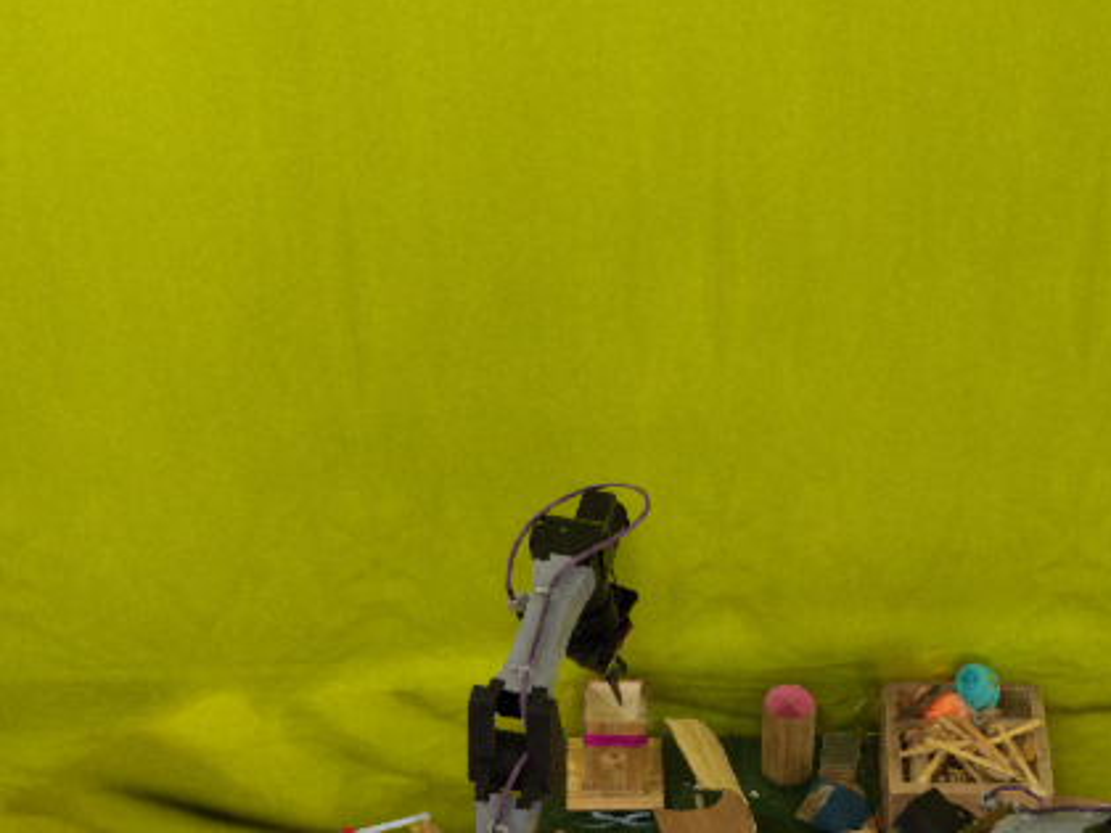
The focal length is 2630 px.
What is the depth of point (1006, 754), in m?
3.12
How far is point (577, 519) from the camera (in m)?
2.90
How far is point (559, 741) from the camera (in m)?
2.78
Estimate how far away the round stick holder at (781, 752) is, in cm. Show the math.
Physical size ≈ 12.1 cm
Edges: (789, 684), (789, 784)
Size in pixels = 784 - 684 = 100 px
Depth = focal length * physical size / size in pixels = 2630 * 12.1 / 100 = 318.2 cm
